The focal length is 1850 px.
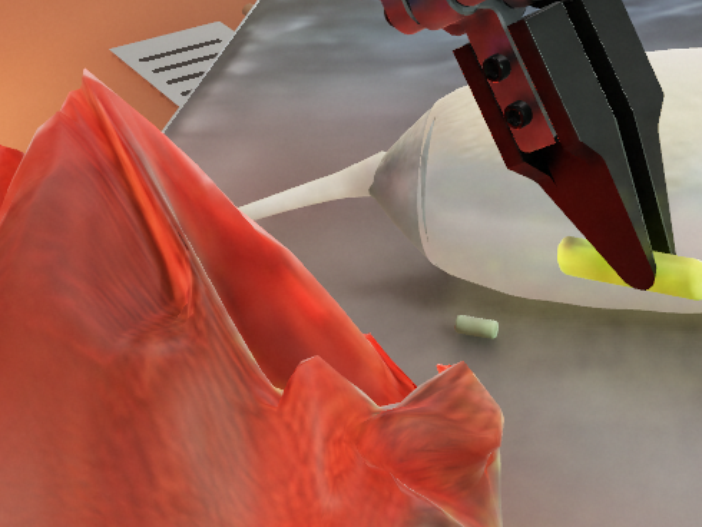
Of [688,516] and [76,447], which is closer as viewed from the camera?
[76,447]

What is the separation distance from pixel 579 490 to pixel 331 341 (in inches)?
3.49

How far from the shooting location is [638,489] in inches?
17.74

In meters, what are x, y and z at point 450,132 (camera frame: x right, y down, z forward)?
(0.027, -0.036, 0.515)

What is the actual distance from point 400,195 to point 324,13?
256 mm

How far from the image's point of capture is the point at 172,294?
350 millimetres

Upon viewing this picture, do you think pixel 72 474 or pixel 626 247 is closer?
pixel 72 474

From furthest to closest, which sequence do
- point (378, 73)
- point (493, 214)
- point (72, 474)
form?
point (378, 73) > point (493, 214) > point (72, 474)

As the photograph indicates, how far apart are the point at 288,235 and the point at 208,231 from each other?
0.654 ft

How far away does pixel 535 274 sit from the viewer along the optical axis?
0.509 metres

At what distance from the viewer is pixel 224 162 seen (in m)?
0.641

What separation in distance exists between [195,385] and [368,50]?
409 millimetres

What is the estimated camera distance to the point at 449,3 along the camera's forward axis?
34.9 cm

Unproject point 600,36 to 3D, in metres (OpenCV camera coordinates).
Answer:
(0.049, -0.045, 0.367)

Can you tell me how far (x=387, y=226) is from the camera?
587mm

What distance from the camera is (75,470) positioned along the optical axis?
12.76 inches

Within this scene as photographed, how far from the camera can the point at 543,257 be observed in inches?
19.82

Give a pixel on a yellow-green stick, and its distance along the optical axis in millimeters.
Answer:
(689, 281), 367 millimeters
